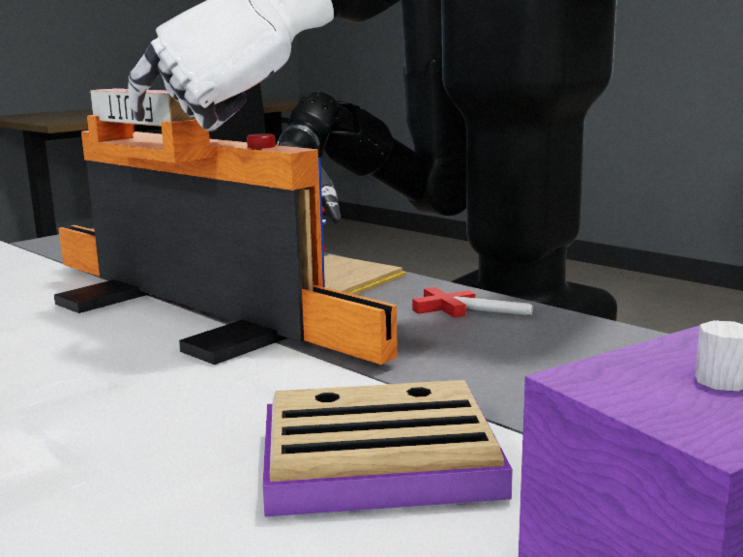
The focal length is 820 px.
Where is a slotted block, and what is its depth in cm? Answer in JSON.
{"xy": [401, 425], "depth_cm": 49.8}
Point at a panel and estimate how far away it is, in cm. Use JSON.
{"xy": [217, 202], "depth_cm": 74.4}
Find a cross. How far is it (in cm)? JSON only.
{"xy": [463, 300], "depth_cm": 80.3}
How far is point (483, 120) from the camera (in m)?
1.074
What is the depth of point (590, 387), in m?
0.365
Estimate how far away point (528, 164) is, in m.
1.059
